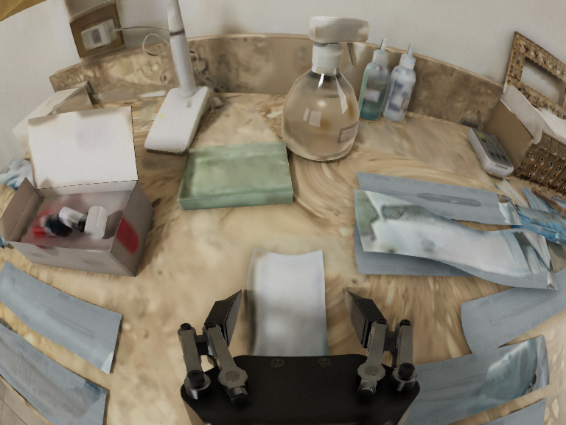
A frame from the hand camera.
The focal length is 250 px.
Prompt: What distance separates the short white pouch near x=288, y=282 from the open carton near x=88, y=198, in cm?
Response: 21.5 centimeters

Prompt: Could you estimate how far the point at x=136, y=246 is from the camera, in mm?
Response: 199 millimeters

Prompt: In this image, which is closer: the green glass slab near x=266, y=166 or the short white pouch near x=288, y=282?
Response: the short white pouch

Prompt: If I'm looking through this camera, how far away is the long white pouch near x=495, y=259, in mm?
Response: 191 millimeters

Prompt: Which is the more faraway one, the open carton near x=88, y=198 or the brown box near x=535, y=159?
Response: the brown box

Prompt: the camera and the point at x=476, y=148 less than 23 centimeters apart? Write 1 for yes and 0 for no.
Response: 0

